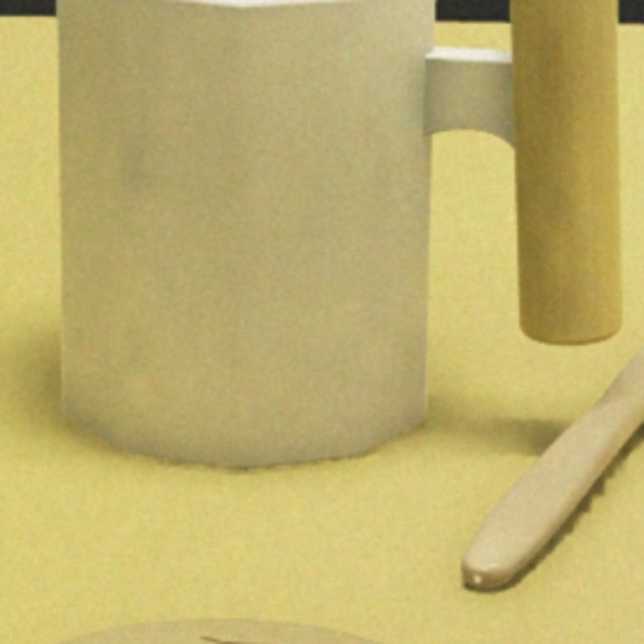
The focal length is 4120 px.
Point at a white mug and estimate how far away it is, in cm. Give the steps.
Position in the image: (208, 163)
Edge pixels: (58, 185), (619, 178)
Apparent size = sqrt((619 - 58)^2 + (185 - 178)^2) = 561 px
Actual size: about 12.2 cm
Distance = focal length * actual size / apparent size = 4120 * 12.2 / 561 = 89.6 cm
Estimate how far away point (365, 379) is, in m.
0.899
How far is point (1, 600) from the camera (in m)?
0.827
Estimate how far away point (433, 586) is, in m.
0.842
